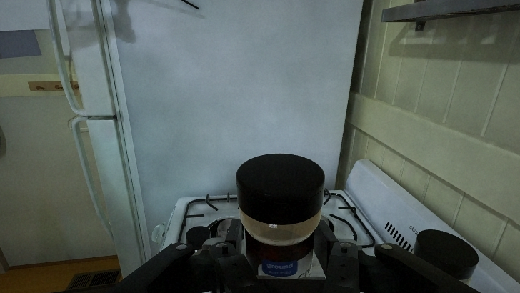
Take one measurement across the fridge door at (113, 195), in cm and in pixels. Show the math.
Physical size ≈ 11.7 cm
Edges: (91, 199), (130, 192)
Apparent size = √((130 − 91)² + (199 − 192)²) = 40 px
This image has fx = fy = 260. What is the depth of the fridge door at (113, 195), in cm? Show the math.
Depth = focal length × physical size / apparent size = 260 × 11.7 / 40 = 76.0 cm
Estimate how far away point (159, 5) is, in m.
0.620
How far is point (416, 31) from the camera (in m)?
0.592
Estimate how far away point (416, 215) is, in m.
0.544
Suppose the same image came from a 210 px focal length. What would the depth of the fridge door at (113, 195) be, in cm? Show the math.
Depth = focal length × physical size / apparent size = 210 × 11.7 / 40 = 61.4 cm
